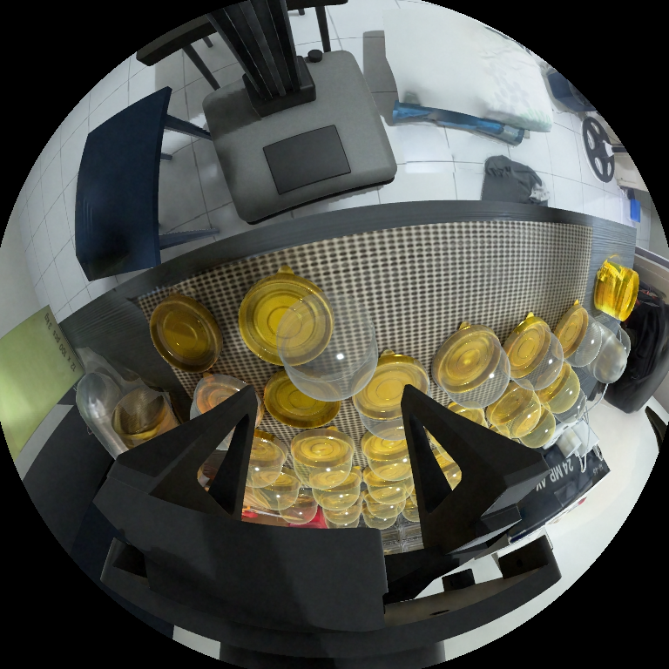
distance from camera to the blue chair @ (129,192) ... 31.0cm.
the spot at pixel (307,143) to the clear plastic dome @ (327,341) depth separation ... 34.7cm.
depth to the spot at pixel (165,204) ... 66.2cm.
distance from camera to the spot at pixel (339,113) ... 43.3cm.
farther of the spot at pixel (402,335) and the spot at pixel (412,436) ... The spot at pixel (402,335).
